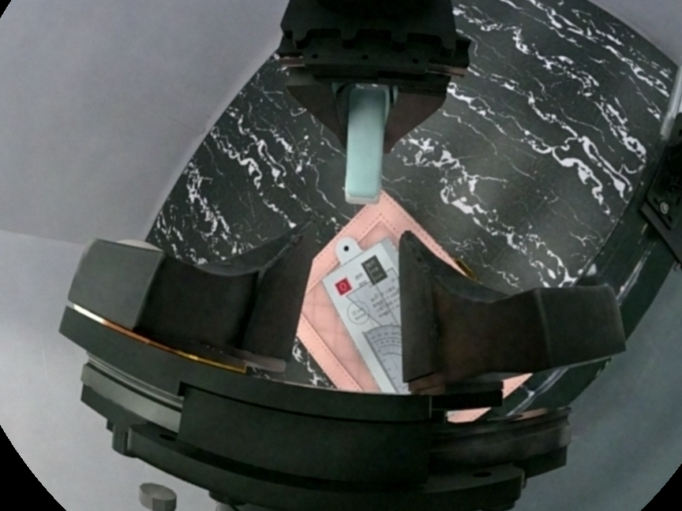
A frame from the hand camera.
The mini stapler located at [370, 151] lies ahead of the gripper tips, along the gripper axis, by 0.041 meters.
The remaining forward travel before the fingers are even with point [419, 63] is 0.028 meters.
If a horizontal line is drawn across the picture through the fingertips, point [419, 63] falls above it.
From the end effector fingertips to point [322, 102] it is 0.063 meters.
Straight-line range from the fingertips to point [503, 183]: 0.271 meters.
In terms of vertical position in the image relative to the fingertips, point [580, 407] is further down.
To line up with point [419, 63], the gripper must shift right.
